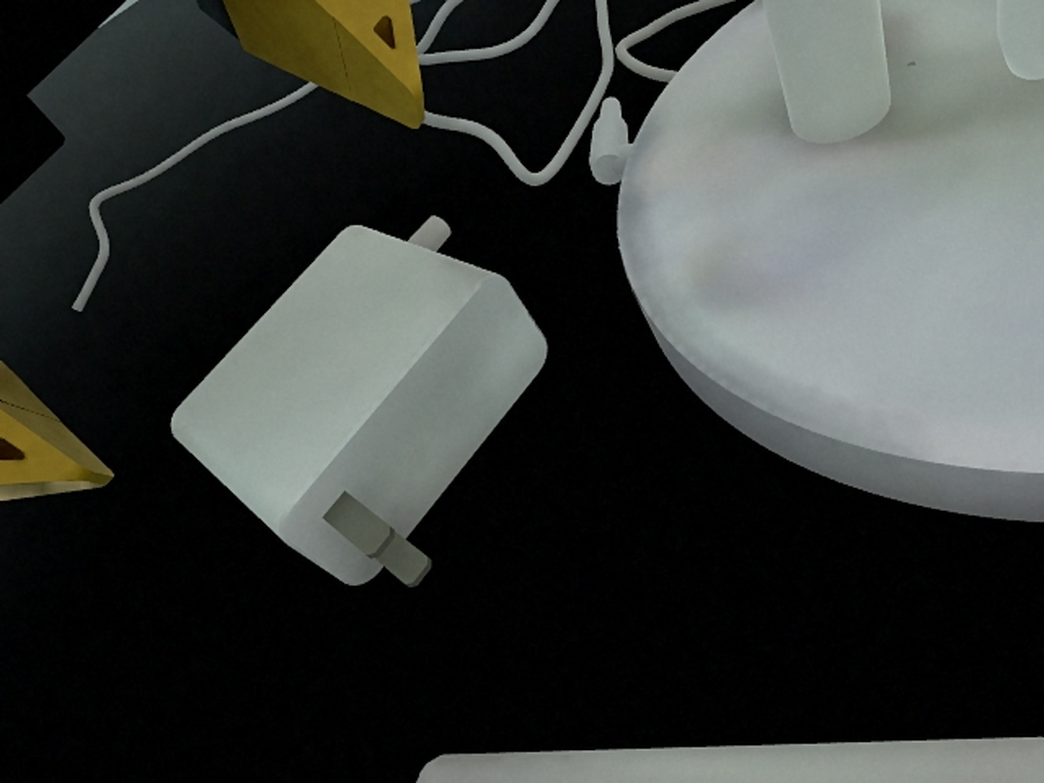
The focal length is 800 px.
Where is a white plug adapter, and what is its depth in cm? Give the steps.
Position in the image: (351, 421)
Endpoints: (268, 526), (502, 276)
Size in the image = √((502 − 268)² + (526 − 276)²) = 342 px
True size ≈ 6.4 cm
Depth = focal length × true size ÷ size in the image = 800 × 6.4 ÷ 342 = 15.0 cm
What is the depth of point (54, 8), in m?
0.17
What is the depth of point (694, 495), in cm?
14.1
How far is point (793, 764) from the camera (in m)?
0.09
